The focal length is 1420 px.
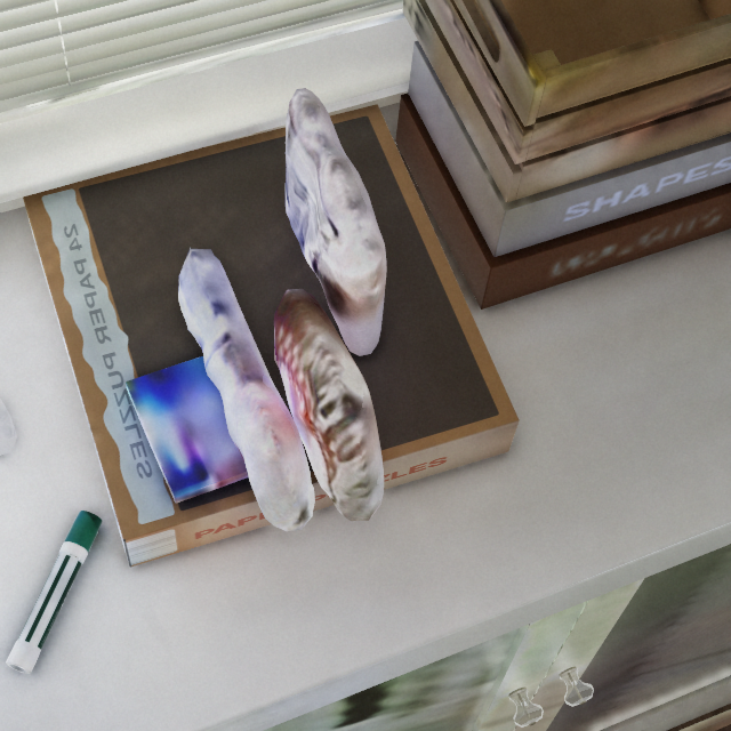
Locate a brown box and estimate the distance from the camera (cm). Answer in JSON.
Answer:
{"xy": [507, 273], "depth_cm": 108.3}

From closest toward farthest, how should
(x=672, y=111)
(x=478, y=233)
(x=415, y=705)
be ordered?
(x=672, y=111), (x=478, y=233), (x=415, y=705)

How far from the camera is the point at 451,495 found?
1041mm

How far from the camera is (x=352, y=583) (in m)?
1.004

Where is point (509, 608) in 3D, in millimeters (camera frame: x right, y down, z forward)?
(102, 171, 1002)

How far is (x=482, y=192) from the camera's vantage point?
1050 mm

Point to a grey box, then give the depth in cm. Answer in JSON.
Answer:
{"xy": [597, 190], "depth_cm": 104.3}

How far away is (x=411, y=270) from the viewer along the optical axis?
1.071 meters

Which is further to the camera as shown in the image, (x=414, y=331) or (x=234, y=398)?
(x=414, y=331)

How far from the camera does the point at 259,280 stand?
3.478 ft

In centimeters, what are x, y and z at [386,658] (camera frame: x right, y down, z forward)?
(1.5, 20.2, 98.0)

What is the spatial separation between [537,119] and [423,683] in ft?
1.791

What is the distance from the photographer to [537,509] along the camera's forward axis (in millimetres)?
1039

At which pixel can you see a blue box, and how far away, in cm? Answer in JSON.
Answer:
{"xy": [189, 407], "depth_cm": 99.2}

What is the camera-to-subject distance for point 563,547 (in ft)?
3.366

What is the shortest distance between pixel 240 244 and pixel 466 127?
7.51 inches

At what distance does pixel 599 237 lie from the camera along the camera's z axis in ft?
3.576

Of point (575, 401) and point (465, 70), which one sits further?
point (575, 401)

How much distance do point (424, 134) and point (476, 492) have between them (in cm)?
29.0

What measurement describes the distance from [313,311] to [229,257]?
126 mm

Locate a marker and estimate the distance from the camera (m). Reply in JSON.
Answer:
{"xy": [66, 560], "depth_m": 0.981}
